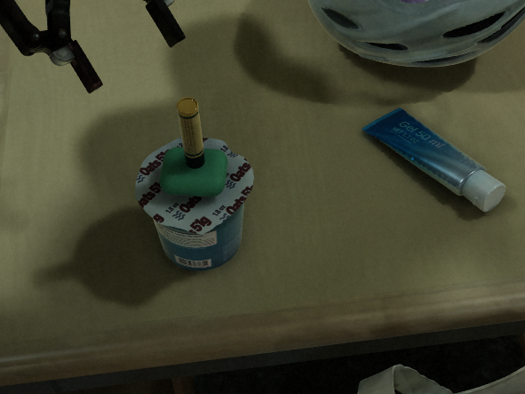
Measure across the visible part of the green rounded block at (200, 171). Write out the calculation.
Physical size ~ 5.2 cm
Edges: (161, 170), (226, 173)
Apparent size = sqrt((226 - 161)**2 + (173 - 170)**2) = 65 px
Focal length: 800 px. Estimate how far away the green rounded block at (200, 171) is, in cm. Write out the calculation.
Distance = focal length * physical size / apparent size = 800 * 5.2 / 65 = 64.0 cm
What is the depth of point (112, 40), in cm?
90.3
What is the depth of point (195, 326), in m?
0.67
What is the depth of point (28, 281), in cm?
69.7
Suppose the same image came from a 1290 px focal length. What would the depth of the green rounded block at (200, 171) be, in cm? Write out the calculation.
Distance = focal length * physical size / apparent size = 1290 * 5.2 / 65 = 103.2 cm
